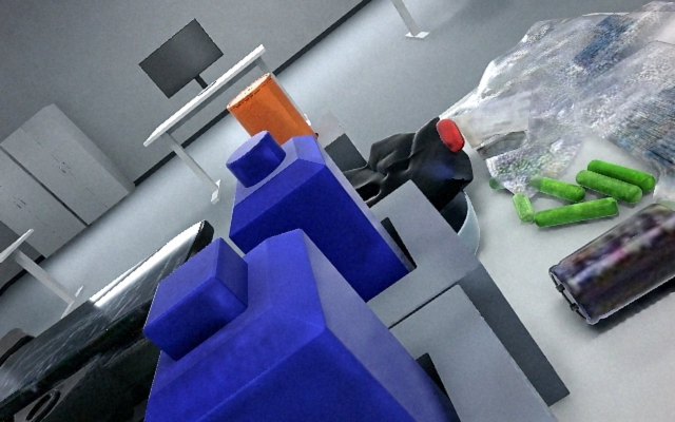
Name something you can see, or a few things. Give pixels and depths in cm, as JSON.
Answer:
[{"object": "small green cylinders", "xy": [583, 208], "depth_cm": 26.0}, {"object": "green cylinder", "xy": [641, 179], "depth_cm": 25.0}, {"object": "dark cylinder", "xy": [637, 261], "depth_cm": 19.6}]

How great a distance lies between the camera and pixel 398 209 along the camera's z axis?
0.23m

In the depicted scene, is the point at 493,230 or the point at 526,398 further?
the point at 493,230

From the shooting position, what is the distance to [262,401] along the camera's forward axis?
8.8 centimetres

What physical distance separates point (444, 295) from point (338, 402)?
3.24 inches

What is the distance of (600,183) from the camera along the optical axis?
26.6 cm

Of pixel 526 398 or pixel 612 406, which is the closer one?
pixel 526 398

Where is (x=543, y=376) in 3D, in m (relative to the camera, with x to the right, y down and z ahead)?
(0.082, 0.065, 0.191)

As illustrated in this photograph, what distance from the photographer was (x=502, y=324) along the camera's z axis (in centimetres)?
17.8

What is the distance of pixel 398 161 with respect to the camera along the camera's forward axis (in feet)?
1.12

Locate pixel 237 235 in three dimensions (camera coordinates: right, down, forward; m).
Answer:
(-0.036, 0.009, 0.172)

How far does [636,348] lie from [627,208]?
3.45 inches

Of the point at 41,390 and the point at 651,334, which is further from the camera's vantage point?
the point at 41,390

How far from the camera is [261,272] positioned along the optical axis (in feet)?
0.34

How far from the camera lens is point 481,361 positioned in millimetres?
135

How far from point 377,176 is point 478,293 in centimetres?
18.5

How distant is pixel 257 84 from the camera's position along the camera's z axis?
0.39 m
